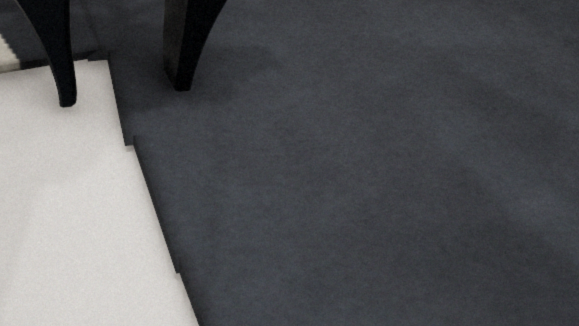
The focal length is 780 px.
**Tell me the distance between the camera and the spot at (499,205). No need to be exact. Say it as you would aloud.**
thirty centimetres

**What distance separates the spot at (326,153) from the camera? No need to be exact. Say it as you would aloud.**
thirty-one centimetres

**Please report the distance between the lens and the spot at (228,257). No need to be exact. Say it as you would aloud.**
twenty-six centimetres

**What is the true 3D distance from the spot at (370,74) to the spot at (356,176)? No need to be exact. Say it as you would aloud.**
eight centimetres

